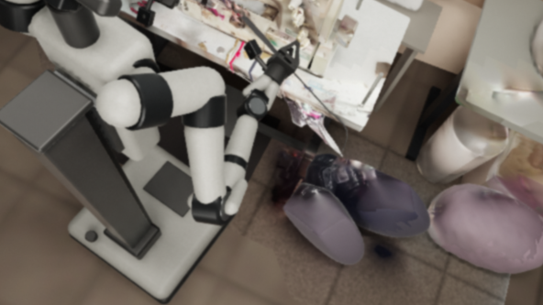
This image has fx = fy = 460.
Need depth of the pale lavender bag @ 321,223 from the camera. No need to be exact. 1.7 m
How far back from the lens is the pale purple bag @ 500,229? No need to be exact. 1.8 m
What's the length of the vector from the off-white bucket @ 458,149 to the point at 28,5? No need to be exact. 1.6 m
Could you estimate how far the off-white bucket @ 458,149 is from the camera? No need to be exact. 1.9 m
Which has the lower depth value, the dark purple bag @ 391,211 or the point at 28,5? The point at 28,5
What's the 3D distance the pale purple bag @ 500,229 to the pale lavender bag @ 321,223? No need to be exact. 0.7 m
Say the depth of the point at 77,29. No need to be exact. 0.7 m
